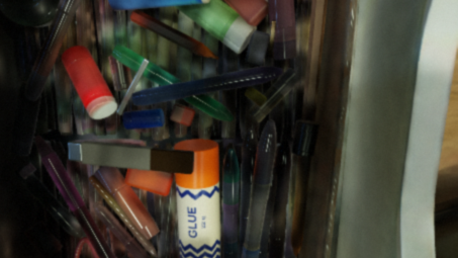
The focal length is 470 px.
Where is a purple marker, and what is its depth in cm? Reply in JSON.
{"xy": [287, 44], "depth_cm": 23.6}
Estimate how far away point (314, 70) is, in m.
0.25
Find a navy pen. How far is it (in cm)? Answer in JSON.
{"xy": [226, 83], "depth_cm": 23.7}
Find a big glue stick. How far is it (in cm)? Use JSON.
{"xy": [205, 222], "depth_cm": 27.4}
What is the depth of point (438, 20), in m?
0.19
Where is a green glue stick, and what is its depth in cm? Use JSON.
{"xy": [226, 21], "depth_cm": 23.8}
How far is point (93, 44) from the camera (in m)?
0.28
